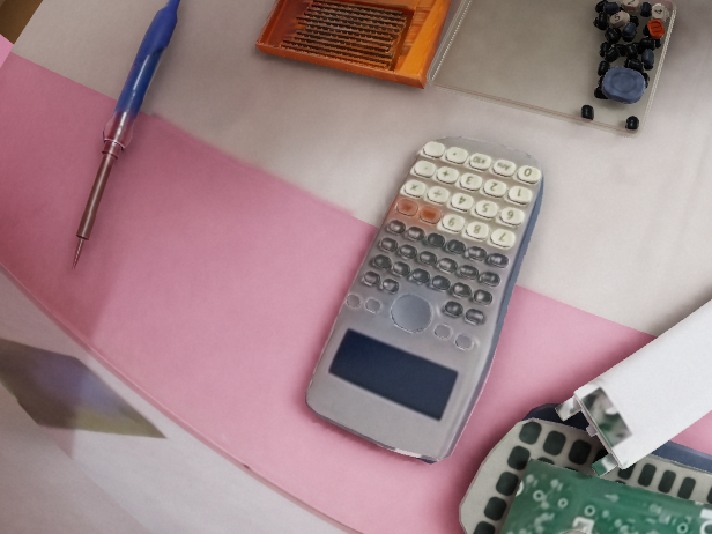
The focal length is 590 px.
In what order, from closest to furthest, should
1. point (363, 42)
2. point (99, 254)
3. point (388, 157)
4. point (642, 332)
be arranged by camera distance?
point (642, 332) → point (388, 157) → point (363, 42) → point (99, 254)

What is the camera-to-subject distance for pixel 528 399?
26.2 centimetres

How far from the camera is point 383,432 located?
0.899 ft

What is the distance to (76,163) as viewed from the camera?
1.425ft

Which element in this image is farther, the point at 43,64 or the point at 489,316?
the point at 43,64

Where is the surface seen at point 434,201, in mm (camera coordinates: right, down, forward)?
(39, -33, 294)

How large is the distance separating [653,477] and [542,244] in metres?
0.12

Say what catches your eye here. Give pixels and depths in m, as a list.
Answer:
- grey calculator (425, 323): 0.278 m
- clear plastic tray (547, 31): 0.301 m
- white cleaning brush (691, 355): 0.212 m
- orange screwdriver bit case (363, 38): 0.341 m

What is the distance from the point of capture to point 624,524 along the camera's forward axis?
21.2 centimetres

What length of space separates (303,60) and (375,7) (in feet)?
0.19

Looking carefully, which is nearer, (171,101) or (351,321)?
(351,321)

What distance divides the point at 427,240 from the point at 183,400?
17.2 centimetres

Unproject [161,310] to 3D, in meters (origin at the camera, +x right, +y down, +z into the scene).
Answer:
(-0.122, 0.030, 0.360)

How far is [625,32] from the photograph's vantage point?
0.896ft

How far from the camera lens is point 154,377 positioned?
0.35 meters

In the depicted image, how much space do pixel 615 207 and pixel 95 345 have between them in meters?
0.33

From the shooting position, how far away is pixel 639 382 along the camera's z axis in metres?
0.22

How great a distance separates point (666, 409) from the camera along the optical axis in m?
0.21
